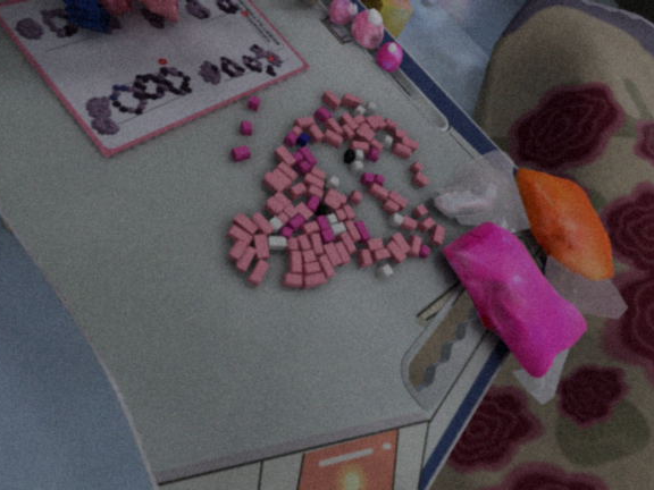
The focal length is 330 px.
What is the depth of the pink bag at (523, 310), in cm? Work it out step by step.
True span ≈ 12.3 cm
Edge pixels: (467, 232), (563, 366)
Span in pixels = √((563 − 467)² + (366 − 232)²) = 165 px
Distance from the camera = focal length × true span / span in pixels = 330 × 12.3 / 165 = 24.6 cm
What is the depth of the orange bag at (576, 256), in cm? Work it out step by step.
True span ≈ 13.2 cm
Edge pixels: (551, 176), (595, 315)
Span in pixels = √((595 − 551)² + (315 − 176)²) = 146 px
Distance from the camera = focal length × true span / span in pixels = 330 × 13.2 / 146 = 29.8 cm
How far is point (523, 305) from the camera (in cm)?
24.3
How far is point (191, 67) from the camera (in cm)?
25.8
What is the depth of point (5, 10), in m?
0.23
